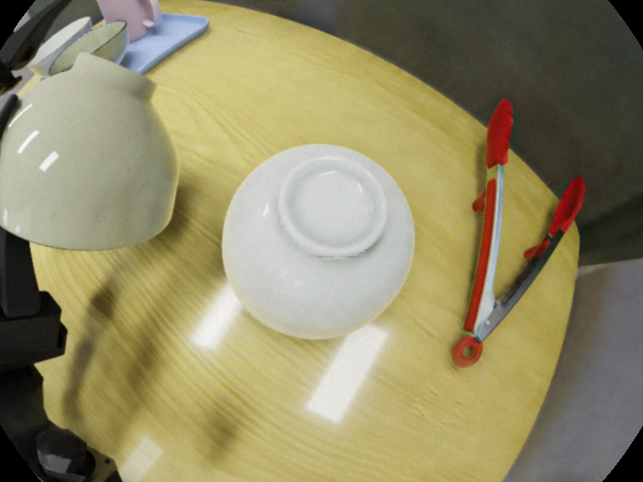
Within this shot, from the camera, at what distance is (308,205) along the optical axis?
4.51 inches

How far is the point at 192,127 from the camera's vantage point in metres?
0.19

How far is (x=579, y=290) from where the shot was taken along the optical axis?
18.8 centimetres

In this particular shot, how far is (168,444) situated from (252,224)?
0.17 meters

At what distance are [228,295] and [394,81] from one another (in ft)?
0.90

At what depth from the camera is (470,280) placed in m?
0.18

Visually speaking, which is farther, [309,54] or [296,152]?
[309,54]

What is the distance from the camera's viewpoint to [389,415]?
14.3 cm

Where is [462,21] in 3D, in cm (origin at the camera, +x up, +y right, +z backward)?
(20.9, 13.4, -15.3)

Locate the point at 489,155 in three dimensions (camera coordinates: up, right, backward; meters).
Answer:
(0.072, 0.142, -0.176)

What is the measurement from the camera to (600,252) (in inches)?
7.25

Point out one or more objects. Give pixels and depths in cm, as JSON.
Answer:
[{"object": "white bowl", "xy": [280, 245], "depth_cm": 11.3}]

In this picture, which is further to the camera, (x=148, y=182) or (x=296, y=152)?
(x=296, y=152)

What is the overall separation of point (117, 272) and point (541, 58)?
0.40 meters

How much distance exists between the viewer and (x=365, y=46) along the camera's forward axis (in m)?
0.26

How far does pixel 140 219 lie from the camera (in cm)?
8.2

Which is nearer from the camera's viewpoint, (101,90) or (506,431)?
(101,90)

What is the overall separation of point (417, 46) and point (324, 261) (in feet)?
0.89
